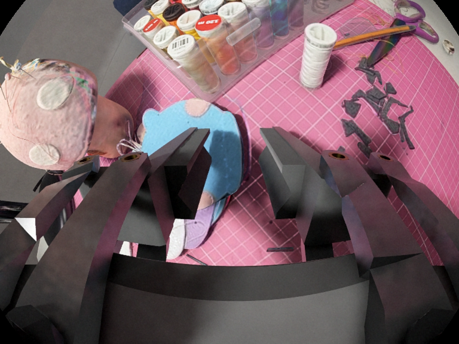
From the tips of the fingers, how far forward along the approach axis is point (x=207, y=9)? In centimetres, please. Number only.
3.1
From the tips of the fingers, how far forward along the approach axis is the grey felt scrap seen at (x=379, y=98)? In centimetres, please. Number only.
2.3
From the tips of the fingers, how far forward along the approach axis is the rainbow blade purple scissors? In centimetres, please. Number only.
4.2
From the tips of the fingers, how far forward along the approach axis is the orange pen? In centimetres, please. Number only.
4.5
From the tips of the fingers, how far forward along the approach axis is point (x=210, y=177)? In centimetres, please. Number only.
0.9
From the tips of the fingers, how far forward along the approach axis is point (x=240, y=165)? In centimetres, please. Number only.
1.2
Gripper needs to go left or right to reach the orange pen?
right
